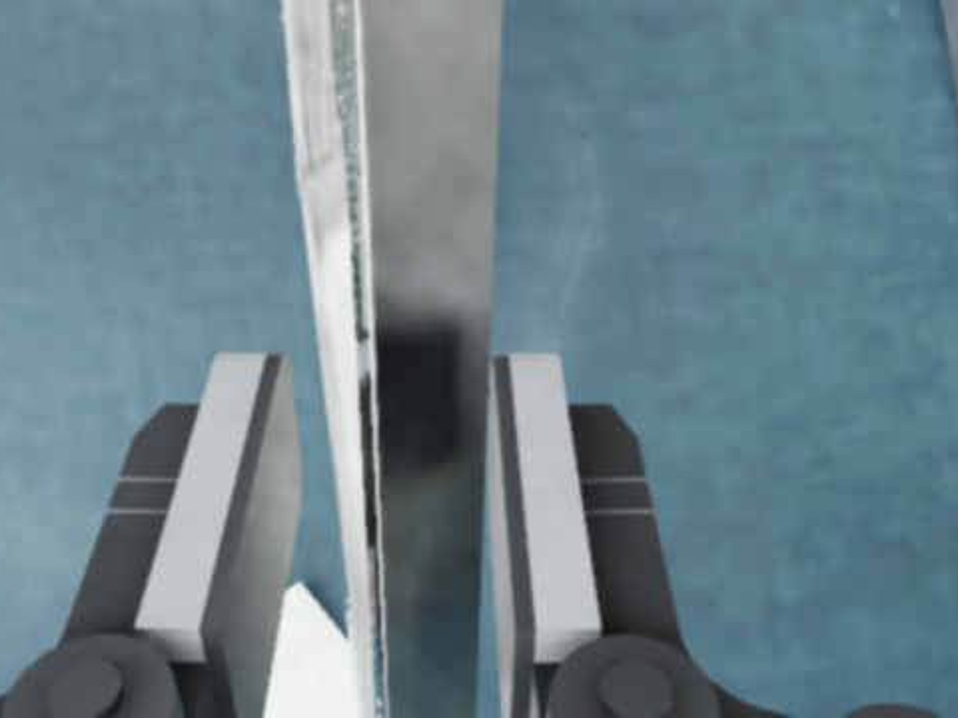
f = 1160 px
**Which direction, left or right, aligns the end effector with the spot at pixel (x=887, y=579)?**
Right

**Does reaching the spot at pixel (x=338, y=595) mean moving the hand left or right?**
Left

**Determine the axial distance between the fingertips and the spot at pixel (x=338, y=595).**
165 mm

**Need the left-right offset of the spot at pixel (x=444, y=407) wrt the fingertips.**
Right 6 mm

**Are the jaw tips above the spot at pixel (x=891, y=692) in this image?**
Yes

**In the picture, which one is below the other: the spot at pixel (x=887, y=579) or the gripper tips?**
The spot at pixel (x=887, y=579)

